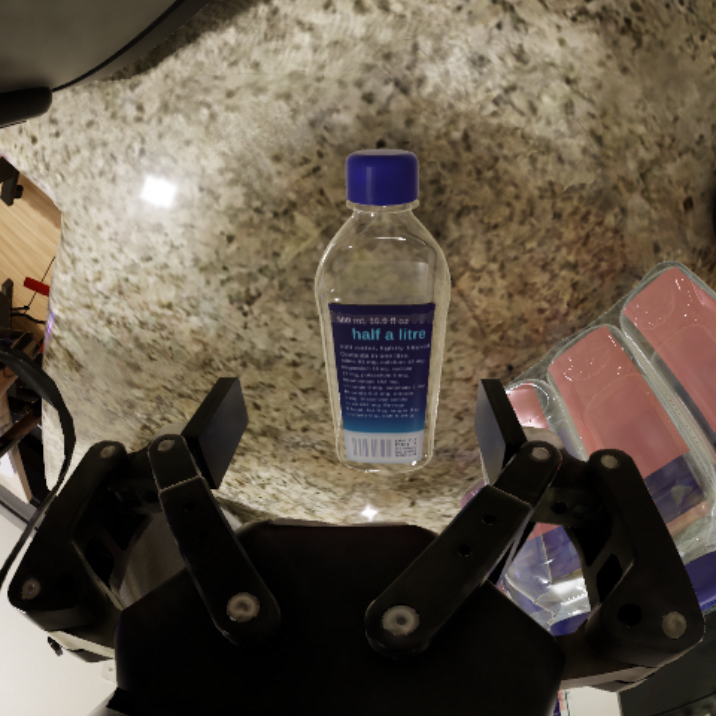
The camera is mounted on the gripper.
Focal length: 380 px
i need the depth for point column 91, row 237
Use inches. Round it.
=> Approx. 8 in.
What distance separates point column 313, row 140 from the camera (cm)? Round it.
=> Approx. 17 cm.
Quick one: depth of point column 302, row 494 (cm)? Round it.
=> Approx. 36 cm.
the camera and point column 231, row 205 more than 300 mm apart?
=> No.
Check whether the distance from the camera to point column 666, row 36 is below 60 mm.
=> No.
